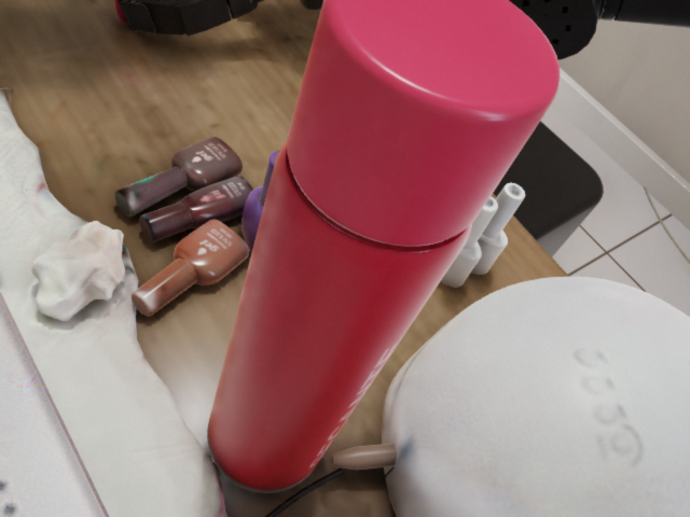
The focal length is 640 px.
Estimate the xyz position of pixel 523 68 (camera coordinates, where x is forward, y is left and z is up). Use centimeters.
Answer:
(14.0, -3.9, 4.2)

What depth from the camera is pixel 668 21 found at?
0.475 metres

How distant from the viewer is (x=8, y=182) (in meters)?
0.366

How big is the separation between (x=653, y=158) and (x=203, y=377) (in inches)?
67.50

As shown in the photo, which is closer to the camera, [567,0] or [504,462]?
[504,462]

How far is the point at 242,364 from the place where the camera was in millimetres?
233

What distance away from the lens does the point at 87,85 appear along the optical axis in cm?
43.9

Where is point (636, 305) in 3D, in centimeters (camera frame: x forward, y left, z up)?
(32.1, -14.6, -2.4)

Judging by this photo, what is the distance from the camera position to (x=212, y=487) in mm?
296

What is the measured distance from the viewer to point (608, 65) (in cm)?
176.0

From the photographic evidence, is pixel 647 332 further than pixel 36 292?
No

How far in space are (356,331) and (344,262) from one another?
32 mm

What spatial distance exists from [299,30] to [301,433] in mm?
396

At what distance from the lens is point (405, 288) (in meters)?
0.174

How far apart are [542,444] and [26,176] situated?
31.4 centimetres

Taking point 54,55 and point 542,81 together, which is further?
point 54,55

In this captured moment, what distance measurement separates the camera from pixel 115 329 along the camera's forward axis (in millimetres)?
330
